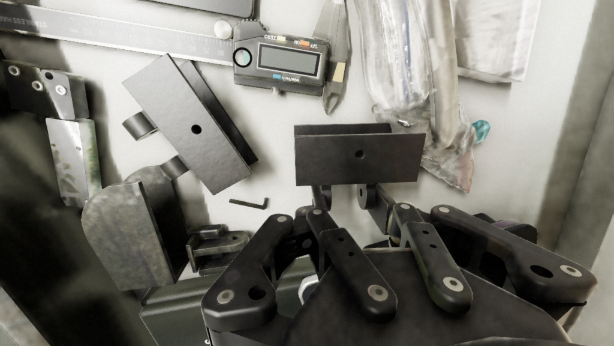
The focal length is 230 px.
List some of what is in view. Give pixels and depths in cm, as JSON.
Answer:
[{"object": "black bracket", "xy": [320, 149], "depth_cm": 12.9}, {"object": "digital caliper", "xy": [249, 52], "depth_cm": 14.1}]

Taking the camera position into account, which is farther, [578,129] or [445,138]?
[578,129]

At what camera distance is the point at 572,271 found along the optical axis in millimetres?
79

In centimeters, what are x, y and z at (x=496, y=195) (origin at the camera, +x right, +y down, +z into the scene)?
(17.1, 2.0, 20.5)

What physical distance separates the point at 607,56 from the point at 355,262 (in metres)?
0.252

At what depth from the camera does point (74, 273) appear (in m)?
0.164

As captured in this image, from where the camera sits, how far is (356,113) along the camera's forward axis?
6.71 inches

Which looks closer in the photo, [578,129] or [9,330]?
[9,330]

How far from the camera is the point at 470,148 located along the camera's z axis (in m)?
0.166

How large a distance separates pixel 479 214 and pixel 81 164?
321 millimetres

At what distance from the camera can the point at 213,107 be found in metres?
0.158

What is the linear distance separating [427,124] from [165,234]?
0.218 metres

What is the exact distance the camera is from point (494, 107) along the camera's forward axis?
176mm

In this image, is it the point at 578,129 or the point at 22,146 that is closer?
the point at 22,146

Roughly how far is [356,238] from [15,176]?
242mm

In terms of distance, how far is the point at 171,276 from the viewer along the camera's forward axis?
16.5 centimetres

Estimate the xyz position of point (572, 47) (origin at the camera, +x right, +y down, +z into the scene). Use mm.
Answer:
(192, -91, 165)

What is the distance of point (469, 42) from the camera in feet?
0.442
